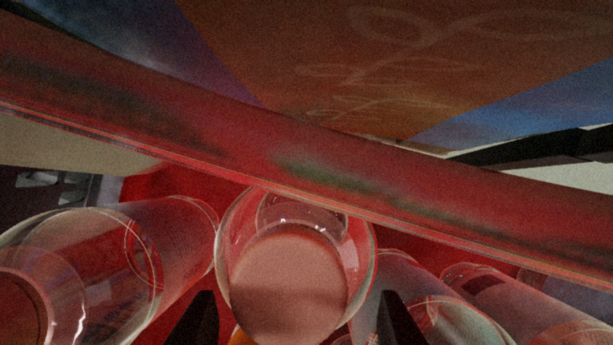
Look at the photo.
- point (351,113) offset left or right of the fingertips: right: 3 centimetres
- forward reach from the jaw tips to point (405,299): 4 centimetres
- point (607,45) along-axis offset from fingertips: 5 centimetres
- point (405,299) left/right of gripper: right
